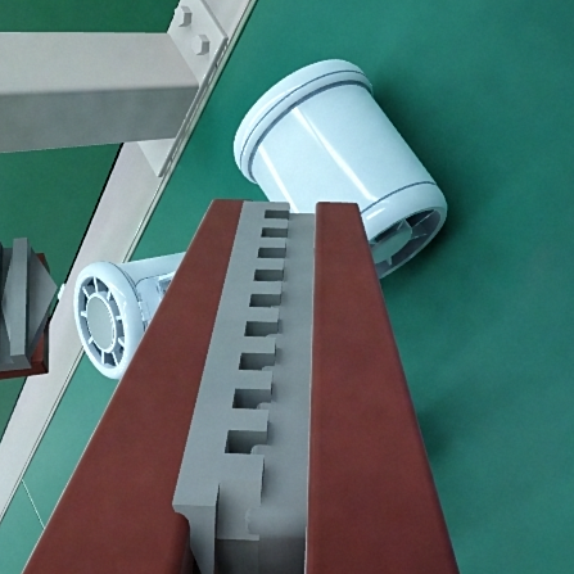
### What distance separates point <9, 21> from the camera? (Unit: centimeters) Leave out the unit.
56

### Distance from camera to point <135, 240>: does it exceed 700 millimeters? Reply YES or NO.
NO.

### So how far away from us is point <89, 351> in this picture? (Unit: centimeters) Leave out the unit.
41

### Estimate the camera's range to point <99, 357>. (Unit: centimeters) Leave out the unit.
41

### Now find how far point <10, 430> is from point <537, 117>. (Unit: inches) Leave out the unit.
22

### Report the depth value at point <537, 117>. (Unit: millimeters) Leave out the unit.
272

